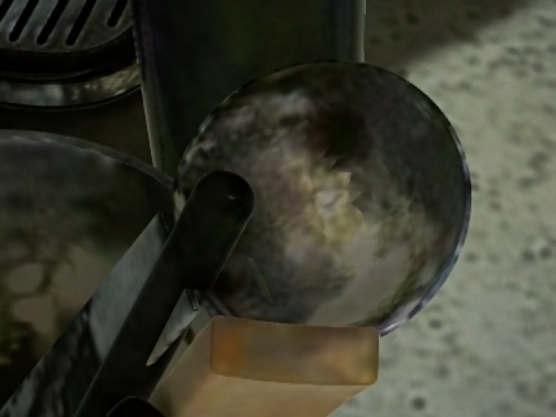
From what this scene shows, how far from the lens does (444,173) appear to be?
43.4 cm

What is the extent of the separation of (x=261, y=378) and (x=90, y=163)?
0.150 meters

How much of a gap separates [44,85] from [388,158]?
0.799 feet

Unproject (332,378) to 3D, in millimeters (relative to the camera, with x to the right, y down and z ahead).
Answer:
(8, 25, 325)

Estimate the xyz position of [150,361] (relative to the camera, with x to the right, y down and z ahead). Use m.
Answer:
(-0.025, 0.030, 0.445)

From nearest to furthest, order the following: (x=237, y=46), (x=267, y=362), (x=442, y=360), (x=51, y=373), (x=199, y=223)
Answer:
(x=267, y=362)
(x=199, y=223)
(x=51, y=373)
(x=237, y=46)
(x=442, y=360)

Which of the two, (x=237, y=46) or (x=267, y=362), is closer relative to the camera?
(x=267, y=362)

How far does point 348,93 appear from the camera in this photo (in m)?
0.443

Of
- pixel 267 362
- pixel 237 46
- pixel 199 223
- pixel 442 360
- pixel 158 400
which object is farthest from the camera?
pixel 442 360

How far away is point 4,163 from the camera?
47.0 cm

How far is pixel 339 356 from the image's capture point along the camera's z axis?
1.070ft

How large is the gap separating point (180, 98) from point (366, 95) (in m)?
0.108

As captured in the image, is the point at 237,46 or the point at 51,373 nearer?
the point at 51,373

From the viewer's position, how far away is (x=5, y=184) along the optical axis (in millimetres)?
477

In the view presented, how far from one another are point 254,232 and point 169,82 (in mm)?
99

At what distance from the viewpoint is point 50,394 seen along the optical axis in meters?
0.484

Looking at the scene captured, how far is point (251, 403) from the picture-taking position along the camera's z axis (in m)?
0.342

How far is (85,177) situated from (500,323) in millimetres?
206

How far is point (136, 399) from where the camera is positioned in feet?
1.184

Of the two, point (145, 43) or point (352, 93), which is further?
point (145, 43)

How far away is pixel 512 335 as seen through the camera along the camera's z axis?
641 millimetres

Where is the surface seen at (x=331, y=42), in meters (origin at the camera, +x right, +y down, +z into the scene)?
(0.012, -0.039, 0.524)

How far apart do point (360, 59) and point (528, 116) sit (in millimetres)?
154
